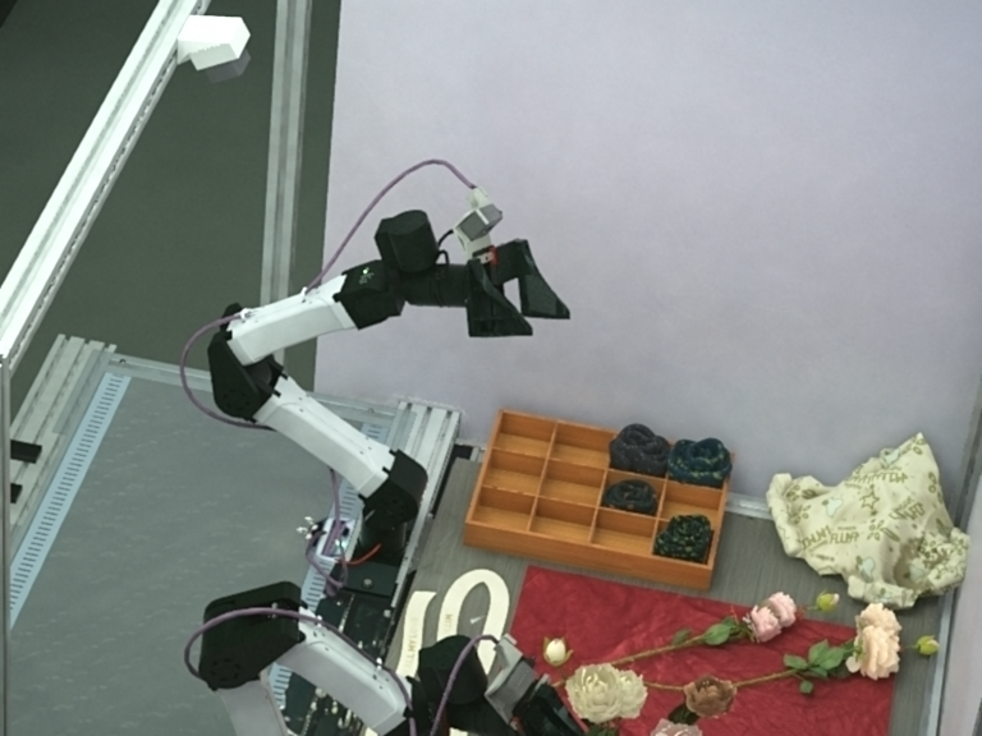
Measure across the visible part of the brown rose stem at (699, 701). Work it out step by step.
True span ≈ 4.7 cm
Edge pixels: (684, 692), (719, 713)
Apparent span = √((719 - 684)² + (713 - 692)²) = 41 px
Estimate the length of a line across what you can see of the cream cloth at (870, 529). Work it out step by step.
True span ≈ 21.2 cm
Edge pixels: (801, 557), (943, 501)
Apparent span = √((943 - 801)² + (557 - 501)²) = 153 px
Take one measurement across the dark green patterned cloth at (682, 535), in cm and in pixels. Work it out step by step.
True span ≈ 6.6 cm
Edge pixels: (662, 531), (709, 541)
Apparent span = √((709 - 662)² + (541 - 531)²) = 48 px
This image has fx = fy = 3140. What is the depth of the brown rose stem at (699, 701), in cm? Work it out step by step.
Distance = focal length · true span / apparent span = 3140 · 4.7 / 41 = 360.0 cm
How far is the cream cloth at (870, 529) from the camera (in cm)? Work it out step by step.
Distance = focal length · true span / apparent span = 3140 · 21.2 / 153 = 435.1 cm
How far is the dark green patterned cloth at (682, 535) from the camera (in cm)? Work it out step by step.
Distance = focal length · true span / apparent span = 3140 · 6.6 / 48 = 431.8 cm
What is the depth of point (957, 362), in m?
4.36
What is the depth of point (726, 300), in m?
4.37
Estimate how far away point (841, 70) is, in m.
4.11
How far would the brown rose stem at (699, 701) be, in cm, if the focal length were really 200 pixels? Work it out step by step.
Distance = focal length · true span / apparent span = 200 · 4.7 / 41 = 22.9 cm
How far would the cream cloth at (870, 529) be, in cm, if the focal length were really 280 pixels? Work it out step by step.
Distance = focal length · true span / apparent span = 280 · 21.2 / 153 = 38.8 cm
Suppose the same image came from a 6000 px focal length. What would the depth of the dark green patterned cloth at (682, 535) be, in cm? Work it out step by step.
Distance = focal length · true span / apparent span = 6000 · 6.6 / 48 = 825.0 cm
